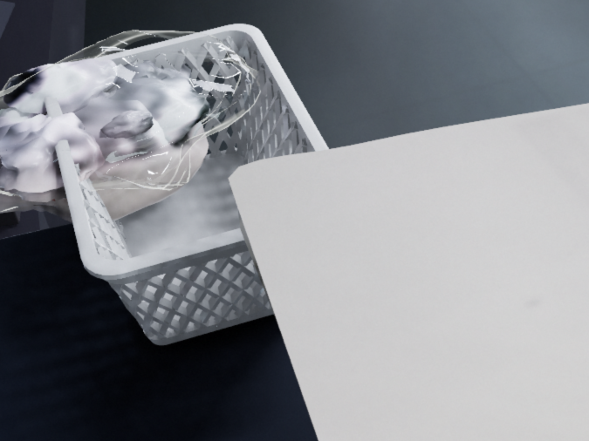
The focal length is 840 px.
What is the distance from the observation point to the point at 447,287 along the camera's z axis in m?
0.286

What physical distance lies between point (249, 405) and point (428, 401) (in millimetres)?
177

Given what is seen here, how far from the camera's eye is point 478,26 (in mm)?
1763

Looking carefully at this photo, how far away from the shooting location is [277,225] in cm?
30.9

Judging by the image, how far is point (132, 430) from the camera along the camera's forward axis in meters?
0.408

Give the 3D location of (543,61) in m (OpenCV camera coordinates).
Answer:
(0.465, -0.297, 1.671)

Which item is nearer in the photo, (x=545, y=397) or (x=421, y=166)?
(x=545, y=397)

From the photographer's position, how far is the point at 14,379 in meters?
0.432

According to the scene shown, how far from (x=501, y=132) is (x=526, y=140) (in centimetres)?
1.0

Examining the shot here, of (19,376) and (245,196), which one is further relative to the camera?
(19,376)

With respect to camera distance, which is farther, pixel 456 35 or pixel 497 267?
pixel 456 35

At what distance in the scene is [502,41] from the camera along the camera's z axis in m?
1.723

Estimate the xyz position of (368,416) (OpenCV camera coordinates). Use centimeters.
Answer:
(2.2, 5.9, 25.1)

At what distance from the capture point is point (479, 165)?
327 millimetres

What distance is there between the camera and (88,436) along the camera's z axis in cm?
40.6

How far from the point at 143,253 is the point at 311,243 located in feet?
0.662

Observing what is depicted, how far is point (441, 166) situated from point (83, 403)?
0.719ft
